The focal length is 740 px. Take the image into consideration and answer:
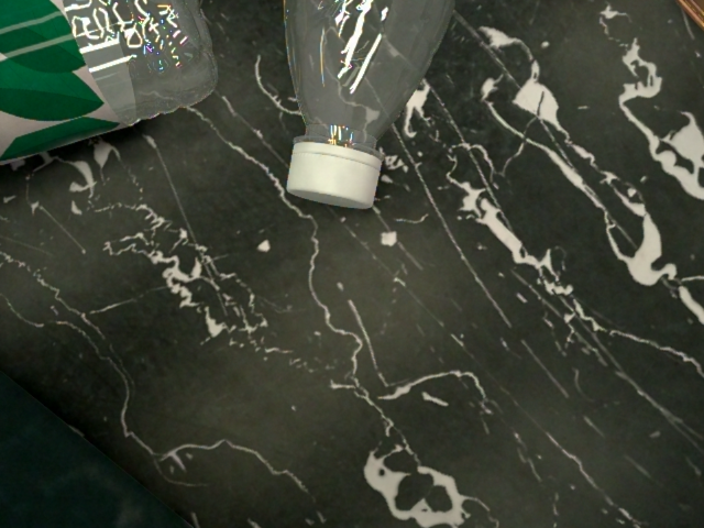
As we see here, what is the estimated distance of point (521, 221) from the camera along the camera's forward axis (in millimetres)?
290

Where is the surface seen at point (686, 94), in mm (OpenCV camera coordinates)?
(132, -67, 292)

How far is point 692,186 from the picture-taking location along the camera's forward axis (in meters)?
0.290

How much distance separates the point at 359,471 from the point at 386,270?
78mm

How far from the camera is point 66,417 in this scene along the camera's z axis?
11.31 inches

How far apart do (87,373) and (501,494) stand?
167 mm

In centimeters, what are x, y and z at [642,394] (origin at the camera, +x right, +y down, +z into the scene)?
(11.2, 5.0, 28.6)

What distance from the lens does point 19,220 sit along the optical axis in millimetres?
291

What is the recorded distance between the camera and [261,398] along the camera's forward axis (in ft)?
0.942

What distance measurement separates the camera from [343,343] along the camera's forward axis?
0.288 metres

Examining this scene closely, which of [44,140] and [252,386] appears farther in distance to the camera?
[252,386]

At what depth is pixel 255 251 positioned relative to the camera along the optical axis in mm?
290

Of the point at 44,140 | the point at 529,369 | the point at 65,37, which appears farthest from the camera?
the point at 529,369

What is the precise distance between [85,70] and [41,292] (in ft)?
0.319

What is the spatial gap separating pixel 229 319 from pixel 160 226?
0.150 feet

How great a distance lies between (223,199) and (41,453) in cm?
11.2

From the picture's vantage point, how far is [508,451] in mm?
286

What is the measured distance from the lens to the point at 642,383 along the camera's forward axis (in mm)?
287

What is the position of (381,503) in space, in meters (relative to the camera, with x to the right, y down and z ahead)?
(0.011, 0.092, 0.285)

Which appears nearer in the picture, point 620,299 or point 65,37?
point 65,37

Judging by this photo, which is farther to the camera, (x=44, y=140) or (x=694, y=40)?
(x=694, y=40)

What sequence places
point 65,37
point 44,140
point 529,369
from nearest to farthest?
point 65,37
point 44,140
point 529,369

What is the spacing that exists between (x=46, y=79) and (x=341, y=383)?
149 mm
